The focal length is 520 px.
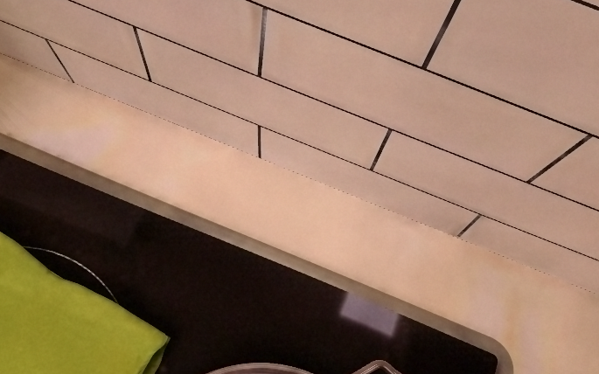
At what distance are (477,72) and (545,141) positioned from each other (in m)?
0.03

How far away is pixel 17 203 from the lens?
229 mm

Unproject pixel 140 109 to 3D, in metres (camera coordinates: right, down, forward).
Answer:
(-0.077, -0.037, 0.254)

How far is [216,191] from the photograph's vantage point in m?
0.24

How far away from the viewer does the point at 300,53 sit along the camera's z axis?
0.16m

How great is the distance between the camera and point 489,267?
0.786 feet

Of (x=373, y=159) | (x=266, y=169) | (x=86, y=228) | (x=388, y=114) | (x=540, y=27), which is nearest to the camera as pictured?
(x=540, y=27)

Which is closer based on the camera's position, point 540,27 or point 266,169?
point 540,27

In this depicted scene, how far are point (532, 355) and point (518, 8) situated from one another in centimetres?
16.8

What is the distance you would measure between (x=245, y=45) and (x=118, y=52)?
6.8 centimetres

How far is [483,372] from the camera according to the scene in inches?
8.62

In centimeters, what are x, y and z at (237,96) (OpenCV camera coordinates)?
(-2.4, -3.5, 20.3)

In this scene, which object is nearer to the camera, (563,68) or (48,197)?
(563,68)

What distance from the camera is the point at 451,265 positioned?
239mm

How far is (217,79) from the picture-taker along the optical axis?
0.20 metres

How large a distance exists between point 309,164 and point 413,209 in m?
0.05

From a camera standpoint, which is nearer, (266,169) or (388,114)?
(388,114)

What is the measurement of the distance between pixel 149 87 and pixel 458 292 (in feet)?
0.54

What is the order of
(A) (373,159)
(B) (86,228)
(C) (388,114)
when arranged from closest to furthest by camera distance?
(C) (388,114) → (A) (373,159) → (B) (86,228)

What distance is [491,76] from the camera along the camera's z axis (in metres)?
0.14

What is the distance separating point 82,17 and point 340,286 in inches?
5.81

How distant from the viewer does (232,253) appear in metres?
0.23

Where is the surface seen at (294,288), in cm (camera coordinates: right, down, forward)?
(-0.2, 4.4, 22.5)
